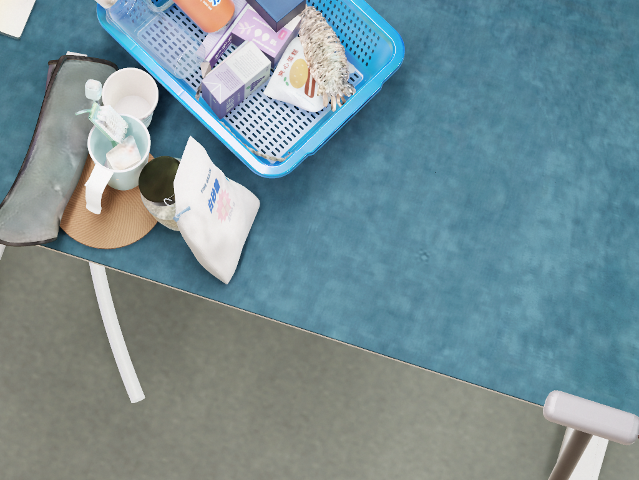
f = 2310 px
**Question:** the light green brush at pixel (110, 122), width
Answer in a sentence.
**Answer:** A gripper closing on the light green brush at pixel (110, 122) needs an opening of about 0.03m.

